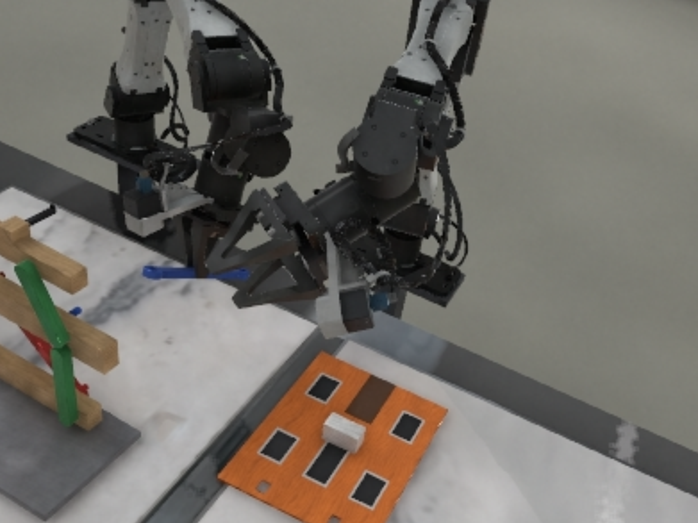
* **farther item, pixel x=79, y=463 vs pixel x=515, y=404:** Pixel x=515, y=404
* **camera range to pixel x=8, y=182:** 1.261 metres
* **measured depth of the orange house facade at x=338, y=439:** 0.925 metres
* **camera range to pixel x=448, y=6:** 0.860 metres
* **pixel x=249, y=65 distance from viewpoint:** 0.902 metres
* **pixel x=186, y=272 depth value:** 0.963 metres
